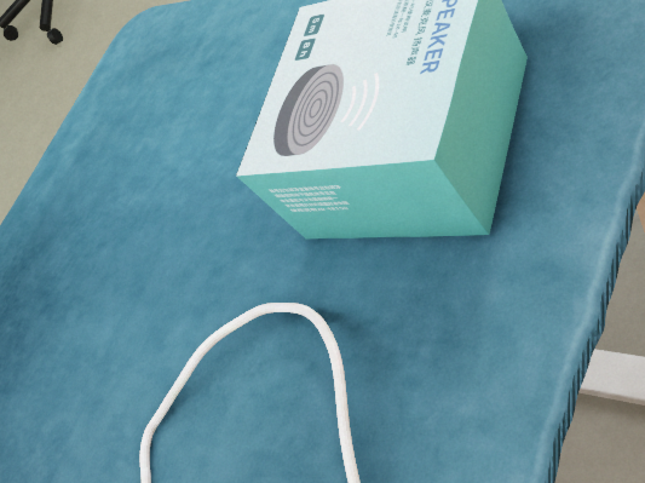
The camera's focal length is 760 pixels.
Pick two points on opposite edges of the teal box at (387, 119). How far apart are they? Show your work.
Real size: about 18.9 cm
Endpoints: (257, 119), (514, 119)
Size in pixels = 514 - 257 = 257 px
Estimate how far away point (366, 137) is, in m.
0.499
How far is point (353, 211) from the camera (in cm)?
54.9
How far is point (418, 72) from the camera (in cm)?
50.5
